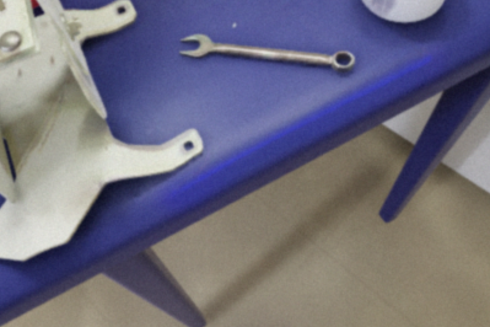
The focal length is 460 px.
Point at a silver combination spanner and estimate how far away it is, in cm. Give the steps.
Position in the image: (323, 60)
Opposite edges: (199, 46), (354, 61)
Size in pixels = √((354 - 199)² + (61 - 46)²) = 156 px
Actual size ≈ 11.4 cm
Depth = focal length · actual size / size in pixels = 460 · 11.4 / 156 = 33.6 cm
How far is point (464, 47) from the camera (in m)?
0.332
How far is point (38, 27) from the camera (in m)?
0.353
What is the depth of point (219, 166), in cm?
30.8
